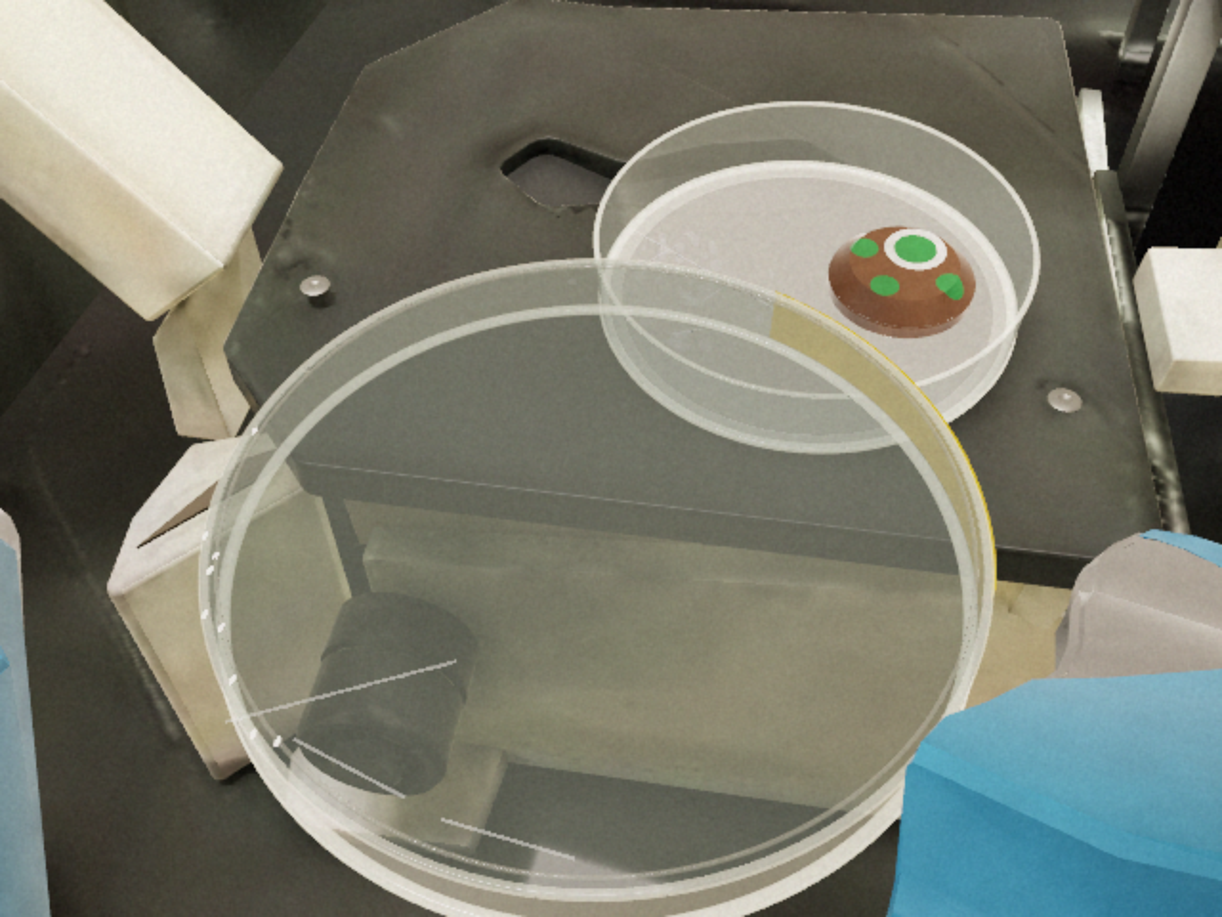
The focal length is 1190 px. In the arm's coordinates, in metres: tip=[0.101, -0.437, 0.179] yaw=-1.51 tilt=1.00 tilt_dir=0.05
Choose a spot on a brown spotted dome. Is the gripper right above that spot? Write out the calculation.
Brown spotted dome: pixel (881, 298)
Spot straight below the gripper: below the image
Gap right in the image ≈ 0.059 m
Gap up in the image ≈ 0.109 m
Image right, in the arm's axes = (cos(yaw), sin(yaw)) = (cos(-1.51), sin(-1.51)) = (0.061, -0.998)
Image up, in the arm's axes = (-sin(yaw), cos(yaw)) = (0.998, 0.061)
Move = gap right · image right + gap up · image up = 0.059 · (0.061, -0.998) + 0.109 · (0.998, 0.061) = (0.112, -0.052) m
Goal = tip + move = (0.101, -0.437) + (0.112, -0.052) = (0.213, -0.489) m
Distance to move = √(0.112² + (-0.052)²) = 0.123 m
Lined up (within 0.02 m)? 0.123 ≥ 0.02, so no
